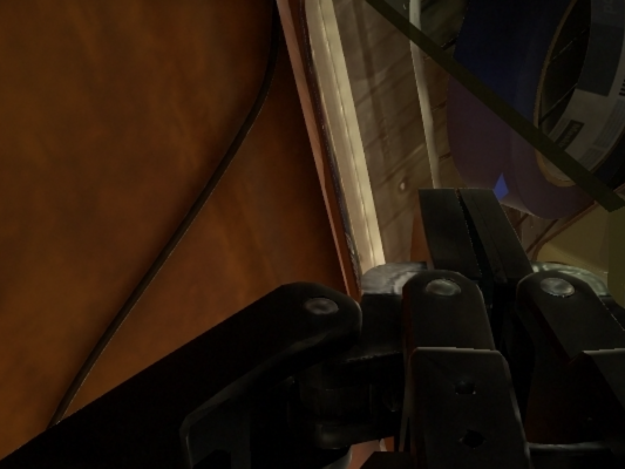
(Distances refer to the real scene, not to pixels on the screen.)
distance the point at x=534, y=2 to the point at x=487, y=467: 21.0 cm
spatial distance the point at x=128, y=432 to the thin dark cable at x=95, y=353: 21.9 cm
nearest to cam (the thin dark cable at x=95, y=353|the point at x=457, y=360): The point at x=457, y=360
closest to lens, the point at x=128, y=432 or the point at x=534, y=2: The point at x=128, y=432
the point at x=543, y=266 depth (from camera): 14.6 cm
